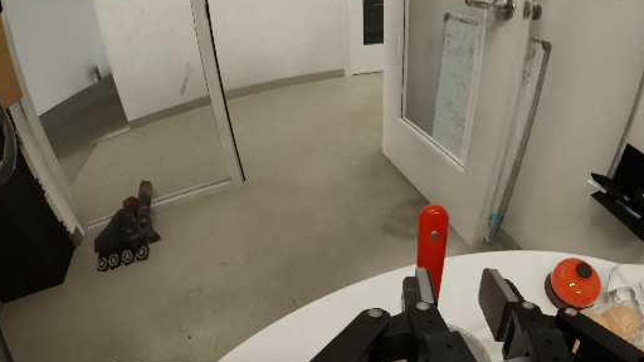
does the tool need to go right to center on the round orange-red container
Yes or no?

Yes.

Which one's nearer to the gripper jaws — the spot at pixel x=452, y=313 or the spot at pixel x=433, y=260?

The spot at pixel x=433, y=260.

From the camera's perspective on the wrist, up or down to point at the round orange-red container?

Down.

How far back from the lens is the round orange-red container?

12.8in.

